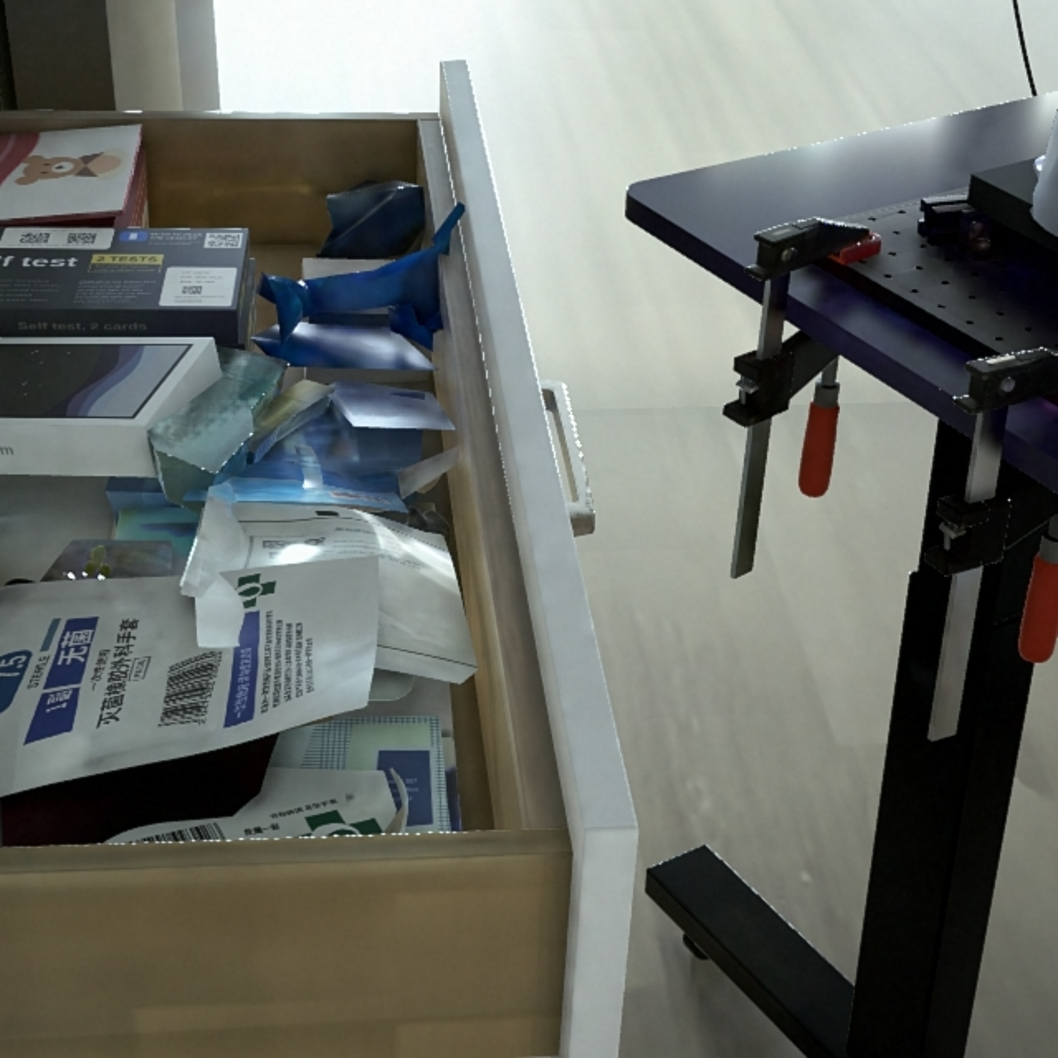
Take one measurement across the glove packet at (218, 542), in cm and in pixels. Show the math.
True size ≈ 2.0 cm
Opposite edges: (198, 537), (241, 548)
Size in pixels = √((241 − 198)² + (548 − 537)²) = 44 px
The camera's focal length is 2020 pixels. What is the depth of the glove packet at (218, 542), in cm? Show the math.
Depth = focal length × true size / size in pixels = 2020 × 2.0 / 44 = 91.8 cm
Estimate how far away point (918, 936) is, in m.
1.487
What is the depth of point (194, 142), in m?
1.324
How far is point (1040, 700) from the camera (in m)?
2.162
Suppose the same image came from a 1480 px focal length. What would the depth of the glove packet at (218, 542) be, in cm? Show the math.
Depth = focal length × true size / size in pixels = 1480 × 2.0 / 44 = 67.3 cm
